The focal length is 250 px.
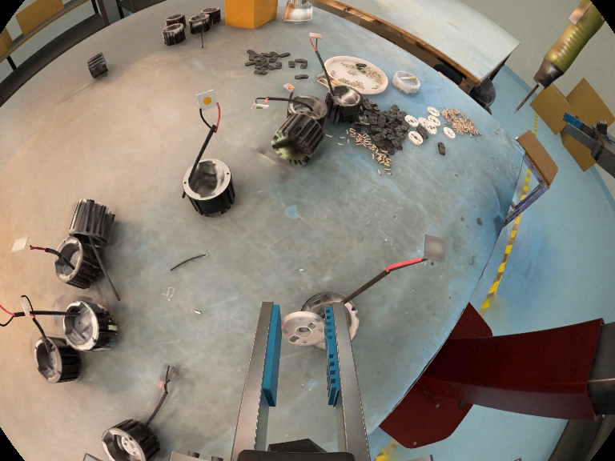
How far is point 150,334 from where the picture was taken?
0.20 metres

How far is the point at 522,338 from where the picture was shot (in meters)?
0.34

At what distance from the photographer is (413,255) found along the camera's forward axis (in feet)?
0.88

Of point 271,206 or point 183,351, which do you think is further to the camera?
point 271,206

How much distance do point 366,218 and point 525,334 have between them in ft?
1.46

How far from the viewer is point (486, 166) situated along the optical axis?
354 mm

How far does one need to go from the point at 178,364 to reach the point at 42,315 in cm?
20.9

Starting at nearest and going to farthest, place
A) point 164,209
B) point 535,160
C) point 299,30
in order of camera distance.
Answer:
point 164,209 < point 299,30 < point 535,160

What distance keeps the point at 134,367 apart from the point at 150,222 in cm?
15.8

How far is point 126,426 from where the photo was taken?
0.14m

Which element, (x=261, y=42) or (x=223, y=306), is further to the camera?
(x=261, y=42)

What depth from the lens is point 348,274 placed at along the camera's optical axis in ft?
0.82

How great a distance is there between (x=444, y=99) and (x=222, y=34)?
49.9 cm

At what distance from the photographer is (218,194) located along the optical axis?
0.738ft

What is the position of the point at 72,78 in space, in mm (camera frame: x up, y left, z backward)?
(373, 577, -339)

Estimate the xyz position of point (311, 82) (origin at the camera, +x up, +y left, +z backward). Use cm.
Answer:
(24.6, -0.7, -36.7)

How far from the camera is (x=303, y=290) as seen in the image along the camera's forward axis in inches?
9.40
